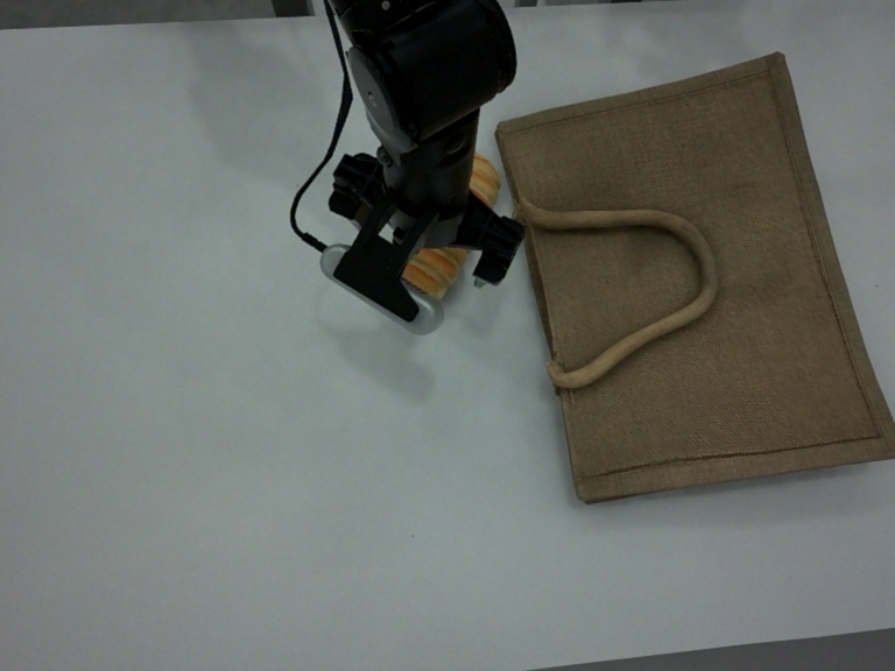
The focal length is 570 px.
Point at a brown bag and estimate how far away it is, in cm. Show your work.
Position in the image: (645, 371)
Endpoints: (647, 87), (740, 481)
Span in pixels = sqrt((740 - 647)**2 + (481 - 87)**2) = 405 px
Real span ~ 36.5 cm
Distance from the camera = focal length * real span / span in pixels = 570 * 36.5 / 405 = 51.4 cm
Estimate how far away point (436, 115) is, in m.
0.270
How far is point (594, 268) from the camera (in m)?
0.503
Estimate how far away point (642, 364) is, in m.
0.470
